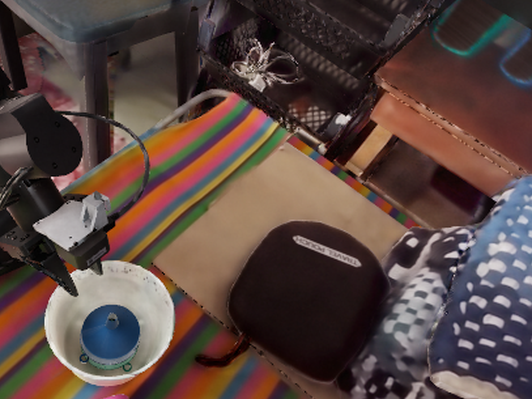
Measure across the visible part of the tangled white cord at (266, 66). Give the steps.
Real size ≈ 16.2 cm
Edge pixels: (244, 51), (292, 83)
Apparent size = √((292 - 244)² + (83 - 51)²) = 58 px
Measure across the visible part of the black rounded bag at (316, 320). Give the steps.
Real size ≈ 22.1 cm
Edge pixels: (236, 278), (362, 344)
Apparent size = √((362 - 236)² + (344 - 278)²) = 142 px
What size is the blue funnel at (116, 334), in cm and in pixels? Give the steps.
Real size ≈ 8.2 cm
Edge pixels: (79, 334), (139, 334)
Apparent size = 139 - 79 = 60 px
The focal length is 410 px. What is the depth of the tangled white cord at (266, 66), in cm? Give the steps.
Distance from the camera = focal length · real size / apparent size = 410 · 16.2 / 58 = 114.5 cm
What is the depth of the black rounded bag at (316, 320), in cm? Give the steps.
Distance from the camera = focal length · real size / apparent size = 410 · 22.1 / 142 = 63.8 cm
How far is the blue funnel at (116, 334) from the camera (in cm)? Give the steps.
Distance from the camera = focal length · real size / apparent size = 410 · 8.2 / 60 = 56.0 cm
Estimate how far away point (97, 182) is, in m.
0.784
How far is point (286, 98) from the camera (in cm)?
110.7
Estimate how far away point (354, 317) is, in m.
0.655
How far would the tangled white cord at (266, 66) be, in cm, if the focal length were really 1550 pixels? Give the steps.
Distance from the camera = focal length · real size / apparent size = 1550 · 16.2 / 58 = 432.9 cm
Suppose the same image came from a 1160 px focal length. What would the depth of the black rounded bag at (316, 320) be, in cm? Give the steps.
Distance from the camera = focal length · real size / apparent size = 1160 · 22.1 / 142 = 180.5 cm
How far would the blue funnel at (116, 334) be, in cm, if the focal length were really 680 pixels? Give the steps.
Distance from the camera = focal length · real size / apparent size = 680 · 8.2 / 60 = 92.9 cm
